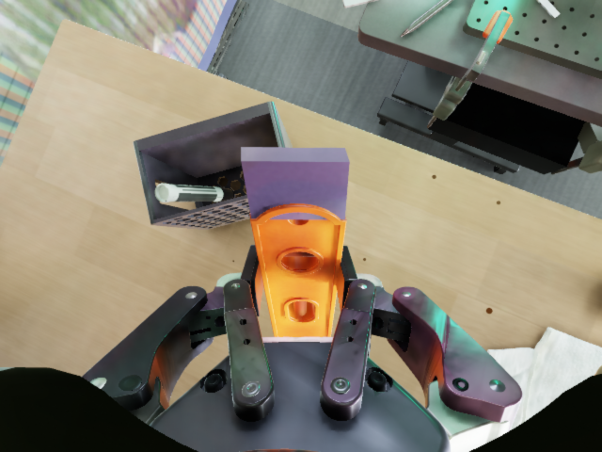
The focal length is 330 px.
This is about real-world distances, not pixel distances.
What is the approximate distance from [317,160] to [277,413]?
0.281ft

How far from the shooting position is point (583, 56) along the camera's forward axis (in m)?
0.413

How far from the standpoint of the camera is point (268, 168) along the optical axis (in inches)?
4.97

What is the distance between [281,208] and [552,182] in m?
1.428

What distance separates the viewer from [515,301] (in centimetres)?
38.8

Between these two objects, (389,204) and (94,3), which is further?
(94,3)

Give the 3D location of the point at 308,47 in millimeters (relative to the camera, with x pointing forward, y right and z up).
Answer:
(1318, 29, 720)

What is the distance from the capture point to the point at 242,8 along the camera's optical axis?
52.53 inches

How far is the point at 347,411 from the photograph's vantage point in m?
0.090

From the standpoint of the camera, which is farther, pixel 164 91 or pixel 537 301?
pixel 164 91

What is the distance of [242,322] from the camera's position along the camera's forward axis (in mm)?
120

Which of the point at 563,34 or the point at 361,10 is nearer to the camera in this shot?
the point at 563,34

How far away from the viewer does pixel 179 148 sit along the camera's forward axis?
1.033ft

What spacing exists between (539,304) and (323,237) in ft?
1.201

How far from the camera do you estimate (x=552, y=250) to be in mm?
387

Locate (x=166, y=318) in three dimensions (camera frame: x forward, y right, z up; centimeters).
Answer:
(12.7, -5.2, -3.6)

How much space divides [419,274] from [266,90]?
1.144 metres
